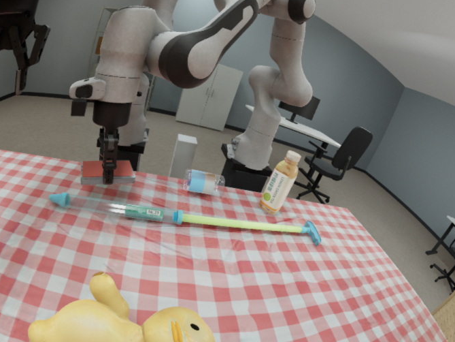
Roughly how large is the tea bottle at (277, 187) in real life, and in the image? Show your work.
Actual span ≈ 16.5 cm
Opposite edges: (266, 211), (291, 160)
Span in the image = √((291 − 266)² + (211 − 160)²) = 57 px
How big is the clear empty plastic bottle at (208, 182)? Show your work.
Actual span ≈ 11.3 cm
Opposite edges: (183, 179), (224, 185)
Span in the image = √((224 − 183)² + (185 − 179)²) = 41 px
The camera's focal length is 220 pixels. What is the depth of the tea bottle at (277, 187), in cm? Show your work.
Depth = focal length × actual span ÷ span in the image = 220 × 16.5 ÷ 57 = 63.7 cm
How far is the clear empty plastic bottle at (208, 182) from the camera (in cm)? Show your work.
Depth = focal length × actual span ÷ span in the image = 220 × 11.3 ÷ 41 = 60.6 cm
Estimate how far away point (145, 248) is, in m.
0.390
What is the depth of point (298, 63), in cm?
63.9
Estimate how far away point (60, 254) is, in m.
0.296
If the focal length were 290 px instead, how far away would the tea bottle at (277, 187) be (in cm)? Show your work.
Depth = focal length × actual span ÷ span in the image = 290 × 16.5 ÷ 57 = 83.9 cm
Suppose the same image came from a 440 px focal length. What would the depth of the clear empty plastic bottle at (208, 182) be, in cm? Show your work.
Depth = focal length × actual span ÷ span in the image = 440 × 11.3 ÷ 41 = 121.3 cm
